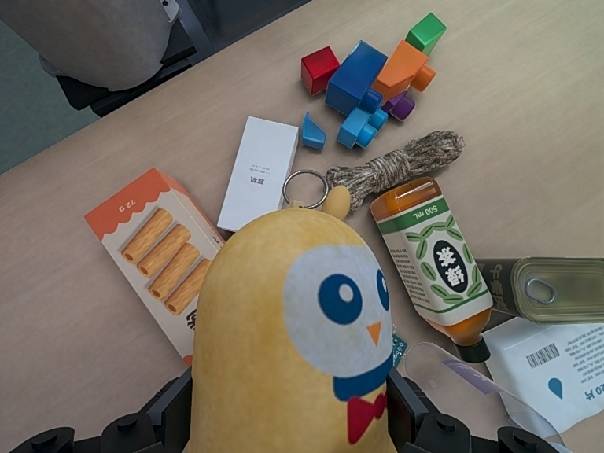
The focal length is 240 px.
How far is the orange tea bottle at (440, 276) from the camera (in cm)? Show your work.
Real span ≈ 17.6 cm
Opposite edges: (398, 187), (473, 344)
Span in pixels = sqrt((473 - 398)^2 + (344 - 187)^2) = 174 px
Depth = focal length * real span / span in pixels = 240 * 17.6 / 174 = 24.3 cm
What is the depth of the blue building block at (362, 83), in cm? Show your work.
Real span ≈ 6.2 cm
Opposite edges: (338, 68), (383, 97)
Span in pixels = sqrt((383 - 338)^2 + (97 - 68)^2) = 54 px
Depth = focal length * real span / span in pixels = 240 * 6.2 / 54 = 27.6 cm
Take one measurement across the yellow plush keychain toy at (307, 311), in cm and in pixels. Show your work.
Real span ≈ 8.4 cm
Opposite edges: (196, 311), (390, 311)
Span in pixels = 390 - 196 = 194 px
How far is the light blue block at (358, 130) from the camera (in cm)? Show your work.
Real span ≈ 3.8 cm
Opposite edges: (344, 121), (371, 139)
Span in pixels = sqrt((371 - 344)^2 + (139 - 121)^2) = 32 px
Depth = focal length * real span / span in pixels = 240 * 3.8 / 32 = 28.5 cm
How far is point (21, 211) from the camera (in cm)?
29.5
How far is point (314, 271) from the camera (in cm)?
9.4
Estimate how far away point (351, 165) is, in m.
0.310
